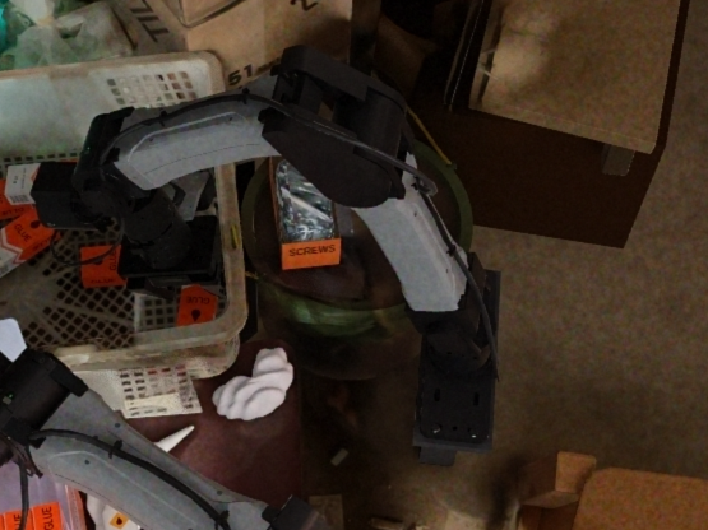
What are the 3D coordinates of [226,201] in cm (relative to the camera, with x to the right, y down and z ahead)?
(-12.8, -6.3, 142.5)

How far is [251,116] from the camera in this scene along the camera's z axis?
1.177 m

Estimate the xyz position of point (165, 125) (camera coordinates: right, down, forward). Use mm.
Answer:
(-166, -123, 1242)

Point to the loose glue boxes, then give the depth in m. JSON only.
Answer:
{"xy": [9, 251], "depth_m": 1.541}

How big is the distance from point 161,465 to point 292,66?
363mm

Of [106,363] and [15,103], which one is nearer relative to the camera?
[106,363]

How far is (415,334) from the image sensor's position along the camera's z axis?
1741 millimetres

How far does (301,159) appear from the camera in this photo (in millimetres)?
1174

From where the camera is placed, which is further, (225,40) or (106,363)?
(225,40)

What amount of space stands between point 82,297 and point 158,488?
590mm

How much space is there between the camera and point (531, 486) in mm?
1681

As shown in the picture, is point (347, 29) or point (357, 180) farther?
point (347, 29)

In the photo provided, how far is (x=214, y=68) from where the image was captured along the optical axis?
1517 millimetres

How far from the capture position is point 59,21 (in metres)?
1.592

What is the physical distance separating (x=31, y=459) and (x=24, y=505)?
0.062 metres

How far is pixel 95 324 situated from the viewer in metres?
1.529

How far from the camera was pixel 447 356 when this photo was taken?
1471mm

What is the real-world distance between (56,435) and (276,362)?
20.14 inches
